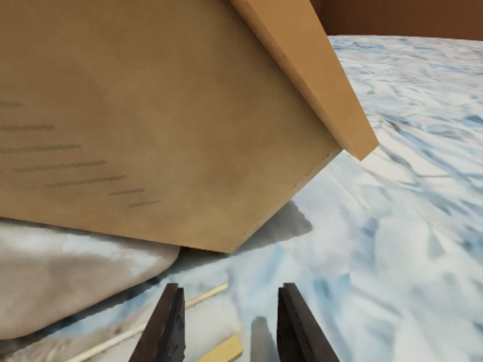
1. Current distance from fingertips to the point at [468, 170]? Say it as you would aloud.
twenty-two centimetres
